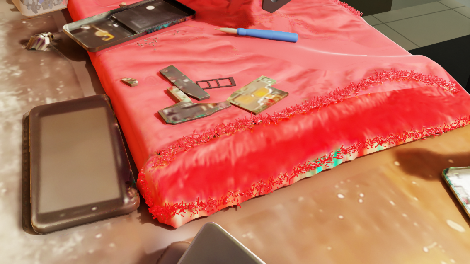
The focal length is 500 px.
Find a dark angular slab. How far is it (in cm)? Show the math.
Position in the image: (175, 117)
Edges: (161, 117), (227, 100)
Size in pixels = sqrt((227 - 161)^2 + (117 - 100)^2) = 68 px
True size ≈ 6.6 cm
Distance from the camera = focal length * true size / size in pixels = 500 * 6.6 / 68 = 48.5 cm
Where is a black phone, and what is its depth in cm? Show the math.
Position in the image: (79, 157)
Edges: (30, 172), (125, 149)
Size in pixels = sqrt((125 - 30)^2 + (172 - 149)^2) = 98 px
True size ≈ 8.2 cm
Distance from the camera = focal length * true size / size in pixels = 500 * 8.2 / 98 = 41.8 cm
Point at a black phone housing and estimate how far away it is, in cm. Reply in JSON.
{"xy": [117, 20], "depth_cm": 63.6}
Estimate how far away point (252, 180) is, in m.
0.40
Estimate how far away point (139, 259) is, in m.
0.36
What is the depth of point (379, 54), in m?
0.58
